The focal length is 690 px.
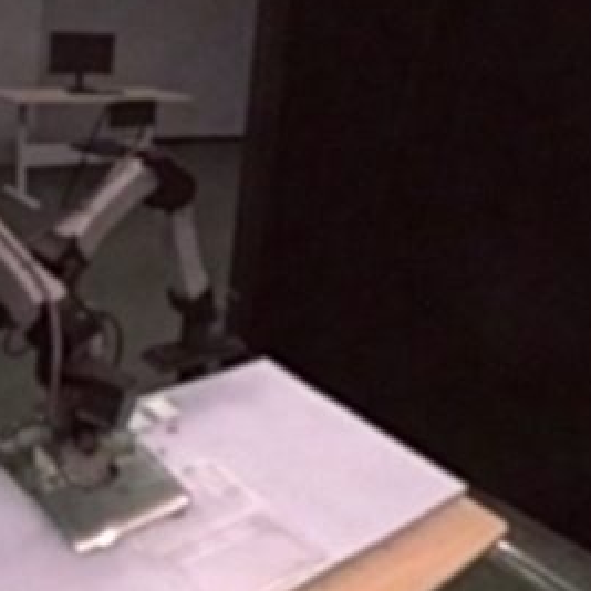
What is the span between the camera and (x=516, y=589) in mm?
1699

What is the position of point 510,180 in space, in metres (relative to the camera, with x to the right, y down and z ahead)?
(0.589, -0.311, 1.795)

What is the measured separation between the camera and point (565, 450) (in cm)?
173.9

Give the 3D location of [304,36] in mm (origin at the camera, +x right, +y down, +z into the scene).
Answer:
(39, -854, 2156)

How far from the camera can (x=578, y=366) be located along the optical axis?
5.544 ft

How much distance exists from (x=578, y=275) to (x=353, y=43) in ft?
3.280

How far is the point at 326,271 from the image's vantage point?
226.0 cm

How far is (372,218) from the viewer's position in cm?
212.3

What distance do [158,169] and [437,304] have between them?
44.50 inches

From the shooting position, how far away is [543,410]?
176.7cm

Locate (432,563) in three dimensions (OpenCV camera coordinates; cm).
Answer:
(20.2, 38.3, 92.2)

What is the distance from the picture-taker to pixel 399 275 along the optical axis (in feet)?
6.835

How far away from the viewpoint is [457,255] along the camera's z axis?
191.7cm

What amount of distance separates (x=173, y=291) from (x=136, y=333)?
1.617 m

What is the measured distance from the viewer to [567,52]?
5.255 ft
